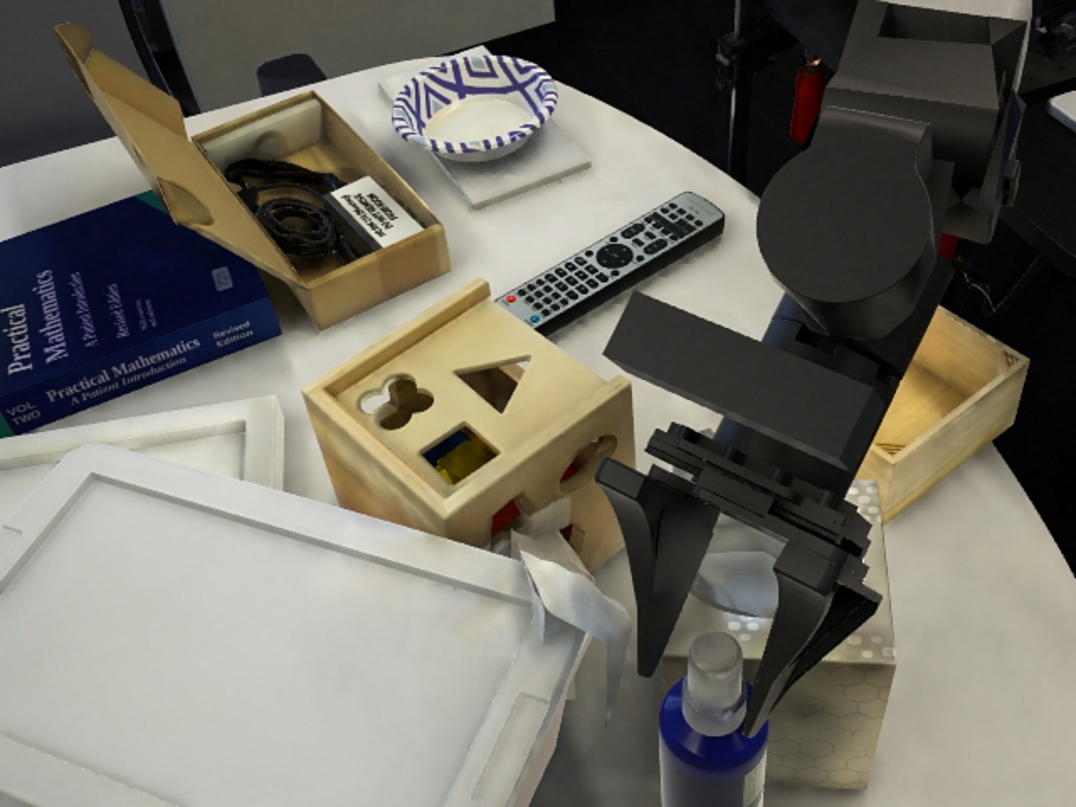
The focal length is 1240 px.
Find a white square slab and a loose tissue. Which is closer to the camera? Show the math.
White square slab: pixel (533, 167), depth ≈ 108.8 cm
Loose tissue: pixel (580, 596), depth ≈ 61.7 cm
Compare the depths: 61.7 < 108.8
Closer: loose tissue
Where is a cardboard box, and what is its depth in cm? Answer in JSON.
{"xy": [311, 140], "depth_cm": 115.2}
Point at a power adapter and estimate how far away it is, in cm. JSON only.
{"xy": [377, 222], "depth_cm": 101.5}
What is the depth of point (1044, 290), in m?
2.012
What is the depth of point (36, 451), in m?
0.878
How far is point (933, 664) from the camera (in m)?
0.726
